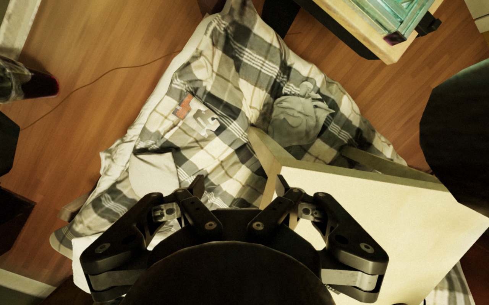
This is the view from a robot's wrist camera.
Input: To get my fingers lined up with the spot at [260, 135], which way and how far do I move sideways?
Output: Looks like 6.0 cm right.
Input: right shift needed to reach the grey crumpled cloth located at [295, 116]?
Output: Yep
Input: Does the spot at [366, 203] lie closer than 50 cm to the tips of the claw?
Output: Yep
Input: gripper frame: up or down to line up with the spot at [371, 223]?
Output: Shift down.
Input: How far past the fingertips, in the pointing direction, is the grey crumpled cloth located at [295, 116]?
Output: The grey crumpled cloth located at [295, 116]: 36.5 cm.
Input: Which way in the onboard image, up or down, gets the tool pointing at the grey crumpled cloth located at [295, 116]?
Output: Shift up.
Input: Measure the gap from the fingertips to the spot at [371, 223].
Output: 32.4 cm, roughly.
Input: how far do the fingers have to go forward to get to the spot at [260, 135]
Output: Roughly 32.7 cm ahead of the tips.
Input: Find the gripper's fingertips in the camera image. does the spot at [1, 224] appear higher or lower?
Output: In the camera image, the spot at [1, 224] appears lower than the gripper's fingertips.
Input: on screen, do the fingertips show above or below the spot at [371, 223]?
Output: The fingertips appear above the spot at [371, 223] in the 2D image.
